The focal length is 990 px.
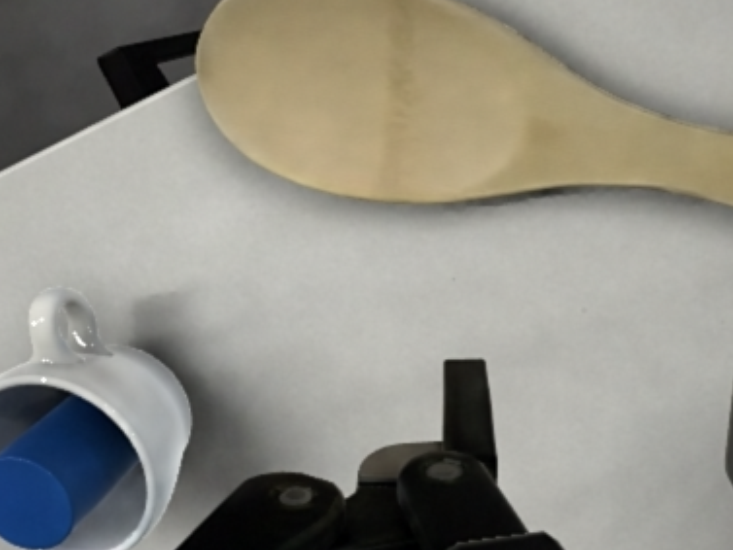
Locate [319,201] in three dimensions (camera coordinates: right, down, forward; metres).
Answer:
(-0.013, -0.021, 0.293)

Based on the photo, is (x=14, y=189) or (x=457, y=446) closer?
(x=457, y=446)

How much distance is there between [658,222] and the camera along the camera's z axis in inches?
10.62

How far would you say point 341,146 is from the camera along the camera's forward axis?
0.28 metres

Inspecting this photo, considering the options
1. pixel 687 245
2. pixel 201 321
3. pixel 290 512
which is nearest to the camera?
pixel 290 512

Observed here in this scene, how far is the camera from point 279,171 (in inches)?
11.04

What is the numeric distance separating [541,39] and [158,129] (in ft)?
0.37

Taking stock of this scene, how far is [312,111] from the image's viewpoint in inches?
10.86

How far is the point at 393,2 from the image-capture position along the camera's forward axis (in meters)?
0.26

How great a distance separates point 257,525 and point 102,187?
21.5cm

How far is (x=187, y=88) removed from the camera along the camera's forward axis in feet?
0.96

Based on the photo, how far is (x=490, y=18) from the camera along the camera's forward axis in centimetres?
25.6

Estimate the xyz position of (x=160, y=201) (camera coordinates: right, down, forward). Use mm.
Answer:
(-62, -22, 306)

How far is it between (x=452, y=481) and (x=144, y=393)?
18.4 cm

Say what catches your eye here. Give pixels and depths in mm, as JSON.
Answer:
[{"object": "wooden spoon", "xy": [430, 59], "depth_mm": 265}]

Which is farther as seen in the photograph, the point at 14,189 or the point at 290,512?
the point at 14,189

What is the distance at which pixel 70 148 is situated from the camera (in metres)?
0.31

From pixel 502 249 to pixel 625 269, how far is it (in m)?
0.04
